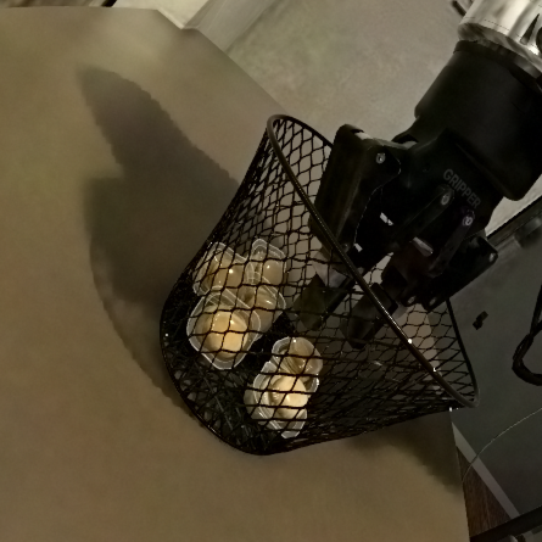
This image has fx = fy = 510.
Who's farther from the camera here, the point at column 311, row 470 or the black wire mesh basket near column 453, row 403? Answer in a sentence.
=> Of the point at column 311, row 470 and the black wire mesh basket near column 453, row 403, the one farther from the camera is the point at column 311, row 470.
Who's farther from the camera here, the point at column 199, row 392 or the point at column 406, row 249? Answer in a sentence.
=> Of the point at column 199, row 392 and the point at column 406, row 249, the one farther from the camera is the point at column 406, row 249.
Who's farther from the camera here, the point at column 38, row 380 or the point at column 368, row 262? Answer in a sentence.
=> Of the point at column 38, row 380 and the point at column 368, row 262, the one farther from the camera is the point at column 368, row 262.
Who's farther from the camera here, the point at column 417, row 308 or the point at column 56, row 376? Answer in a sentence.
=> Of the point at column 417, row 308 and the point at column 56, row 376, the one farther from the camera is the point at column 417, row 308.
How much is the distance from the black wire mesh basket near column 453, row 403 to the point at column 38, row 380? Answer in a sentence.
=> The vector from the black wire mesh basket near column 453, row 403 to the point at column 38, row 380 has a length of 6.8 inches.
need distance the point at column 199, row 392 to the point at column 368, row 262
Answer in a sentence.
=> The actual distance between the point at column 199, row 392 and the point at column 368, row 262 is close to 4.3 inches.
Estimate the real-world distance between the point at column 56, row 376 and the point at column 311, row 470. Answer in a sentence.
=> The distance from the point at column 56, row 376 to the point at column 311, row 470 is 6.6 inches.
